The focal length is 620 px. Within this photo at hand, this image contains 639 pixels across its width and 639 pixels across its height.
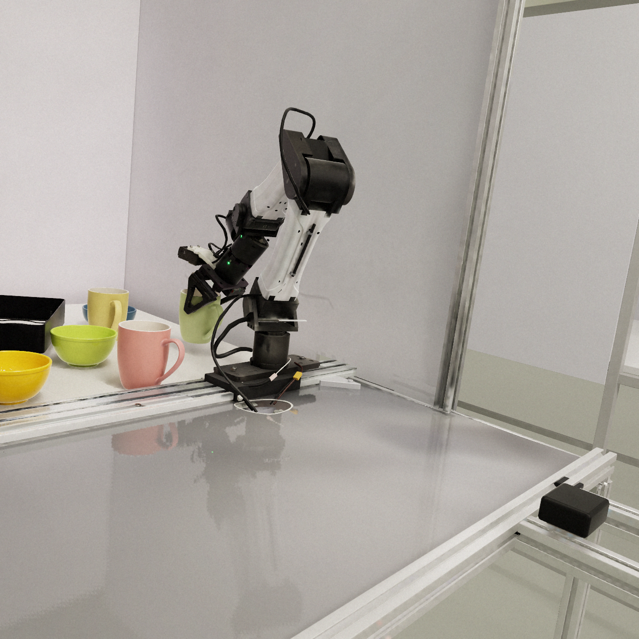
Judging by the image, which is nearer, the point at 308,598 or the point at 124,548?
the point at 308,598

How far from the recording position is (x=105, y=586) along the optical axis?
1.641 feet

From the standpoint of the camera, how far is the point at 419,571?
0.566 meters

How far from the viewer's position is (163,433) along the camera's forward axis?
0.831 m

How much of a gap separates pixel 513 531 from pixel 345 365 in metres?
0.629

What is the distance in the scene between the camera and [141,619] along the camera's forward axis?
0.467 metres

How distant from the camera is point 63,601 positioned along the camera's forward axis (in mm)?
477

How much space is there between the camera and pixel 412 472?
79.8 centimetres

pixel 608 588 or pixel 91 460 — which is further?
pixel 91 460

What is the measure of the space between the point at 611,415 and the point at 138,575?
4.886 ft

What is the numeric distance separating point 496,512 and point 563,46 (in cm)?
147.6

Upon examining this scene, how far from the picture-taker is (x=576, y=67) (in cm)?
167.1

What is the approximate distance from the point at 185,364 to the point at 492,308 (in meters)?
1.059

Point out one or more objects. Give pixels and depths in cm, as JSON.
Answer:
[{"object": "pink mug", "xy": [142, 364], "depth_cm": 96.7}, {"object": "lime green bowl", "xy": [90, 346], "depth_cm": 104.9}]

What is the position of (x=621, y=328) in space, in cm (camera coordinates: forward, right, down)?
(163.5, 80.2, 2.5)

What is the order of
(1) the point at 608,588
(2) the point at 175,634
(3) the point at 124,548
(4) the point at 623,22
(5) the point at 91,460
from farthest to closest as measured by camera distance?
1. (4) the point at 623,22
2. (5) the point at 91,460
3. (1) the point at 608,588
4. (3) the point at 124,548
5. (2) the point at 175,634

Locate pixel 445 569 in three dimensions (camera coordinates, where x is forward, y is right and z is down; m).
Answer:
(0.562, 0.115, 0.228)

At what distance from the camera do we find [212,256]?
4.082 ft
